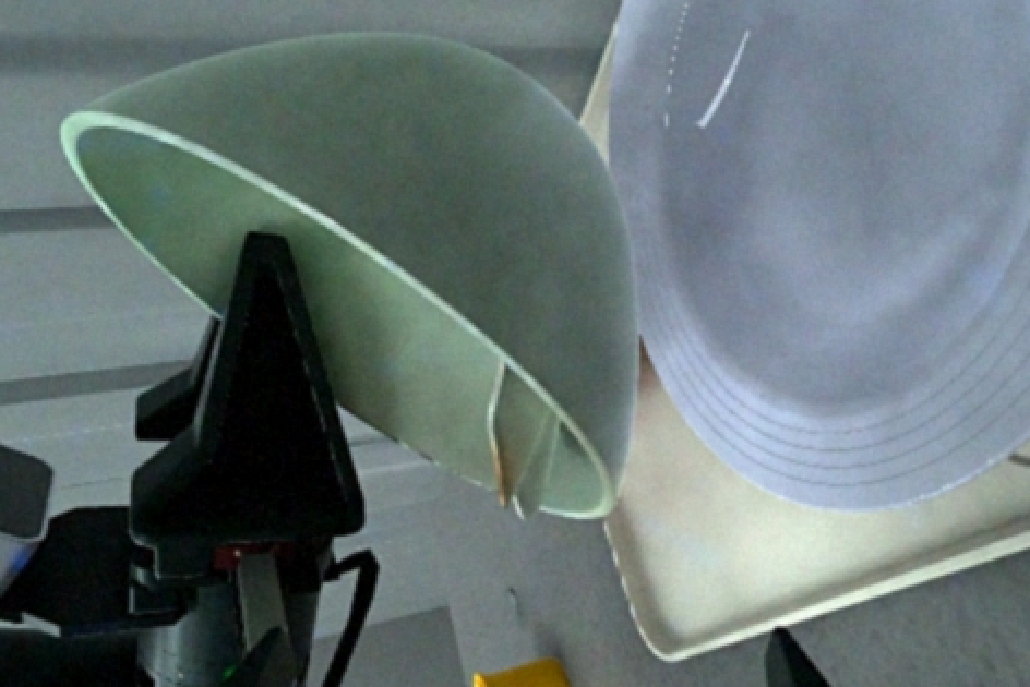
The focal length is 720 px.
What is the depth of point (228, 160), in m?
0.10
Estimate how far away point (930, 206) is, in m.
0.20
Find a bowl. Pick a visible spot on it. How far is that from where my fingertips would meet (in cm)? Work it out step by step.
Where the fingertips would meet: at (533, 649), depth: about 11.4 cm
Bowl: at (457, 243), depth: about 10.8 cm
Forward = object depth - fingertip depth = 10.8 - 11.4 = -0.6 cm
Right of the fingertips: about -1.1 cm
Down from the fingertips: about -6.2 cm
Straight-line distance = sqrt(forward^2 + right^2 + down^2) = sqrt((-0.6)^2 + (-1.1)^2 + (-6.2)^2) = 6.3 cm
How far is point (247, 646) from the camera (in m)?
0.18
